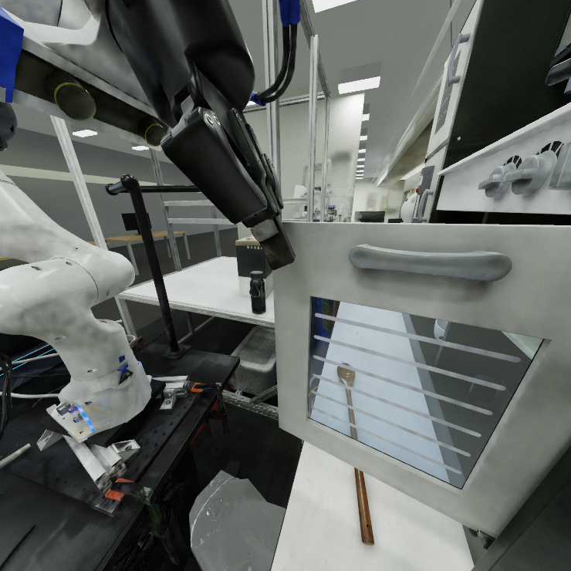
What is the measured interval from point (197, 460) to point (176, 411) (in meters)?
0.852

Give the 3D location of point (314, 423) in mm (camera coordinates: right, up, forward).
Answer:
(43, -208, 300)

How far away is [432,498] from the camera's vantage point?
0.242m

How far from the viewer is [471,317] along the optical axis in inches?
6.53

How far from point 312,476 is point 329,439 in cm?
11.6

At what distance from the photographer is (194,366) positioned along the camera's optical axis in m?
0.740

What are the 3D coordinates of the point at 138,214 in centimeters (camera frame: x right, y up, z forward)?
(-44.9, 21.2, 61.1)

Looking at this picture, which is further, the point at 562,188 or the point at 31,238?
the point at 31,238

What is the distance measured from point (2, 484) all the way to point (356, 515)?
723 mm

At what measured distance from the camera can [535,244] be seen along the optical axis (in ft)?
0.448

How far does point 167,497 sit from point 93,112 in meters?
0.696

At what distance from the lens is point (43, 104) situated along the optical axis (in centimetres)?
12.9

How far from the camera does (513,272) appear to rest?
146 millimetres

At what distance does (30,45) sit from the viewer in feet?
0.358

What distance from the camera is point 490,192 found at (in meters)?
0.311

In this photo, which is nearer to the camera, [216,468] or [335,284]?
[335,284]

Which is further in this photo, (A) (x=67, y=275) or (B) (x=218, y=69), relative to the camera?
(A) (x=67, y=275)
